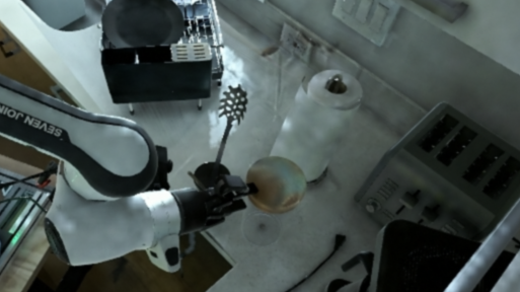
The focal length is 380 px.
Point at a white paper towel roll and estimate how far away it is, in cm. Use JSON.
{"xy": [313, 116], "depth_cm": 78.4}
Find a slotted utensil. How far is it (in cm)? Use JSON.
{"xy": [213, 174], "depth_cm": 83.5}
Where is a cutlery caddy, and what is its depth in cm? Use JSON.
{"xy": [156, 71], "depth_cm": 93.8}
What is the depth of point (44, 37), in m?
1.220
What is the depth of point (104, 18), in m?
1.043
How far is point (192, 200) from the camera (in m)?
0.605
